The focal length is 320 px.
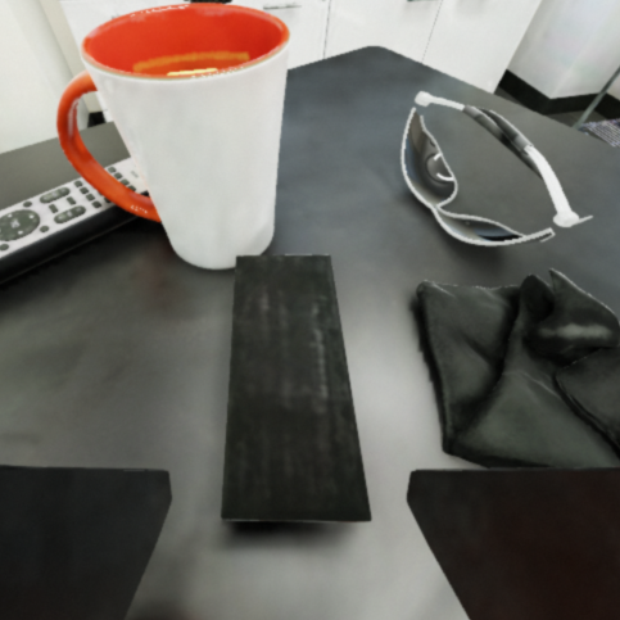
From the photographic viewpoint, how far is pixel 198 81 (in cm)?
11.5

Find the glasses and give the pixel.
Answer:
(428,170)

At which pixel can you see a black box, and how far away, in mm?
[283,372], 138 mm

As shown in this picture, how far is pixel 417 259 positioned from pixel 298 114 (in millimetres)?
214

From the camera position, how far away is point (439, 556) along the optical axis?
0.08m

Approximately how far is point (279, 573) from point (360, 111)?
0.39 metres

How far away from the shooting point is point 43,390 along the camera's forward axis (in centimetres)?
14.8

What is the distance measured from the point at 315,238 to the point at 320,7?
1469 millimetres

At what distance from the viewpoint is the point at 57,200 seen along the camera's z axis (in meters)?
0.20

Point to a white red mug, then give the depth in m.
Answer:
(203, 172), 0.146 m

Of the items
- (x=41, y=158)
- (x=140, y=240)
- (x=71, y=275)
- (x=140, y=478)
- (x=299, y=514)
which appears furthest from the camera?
(x=41, y=158)

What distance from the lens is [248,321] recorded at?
0.15m

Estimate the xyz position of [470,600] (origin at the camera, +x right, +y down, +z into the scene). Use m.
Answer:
(0.034, 0.063, 0.071)

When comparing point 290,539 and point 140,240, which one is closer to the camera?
point 290,539

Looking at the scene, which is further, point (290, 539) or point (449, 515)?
point (290, 539)

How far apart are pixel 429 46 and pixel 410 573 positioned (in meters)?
1.89

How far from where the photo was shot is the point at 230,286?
19.9 cm

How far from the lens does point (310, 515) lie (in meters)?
0.11

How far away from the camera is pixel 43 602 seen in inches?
1.53

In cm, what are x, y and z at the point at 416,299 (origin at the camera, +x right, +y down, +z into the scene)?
(6.3, -0.5, 20.7)
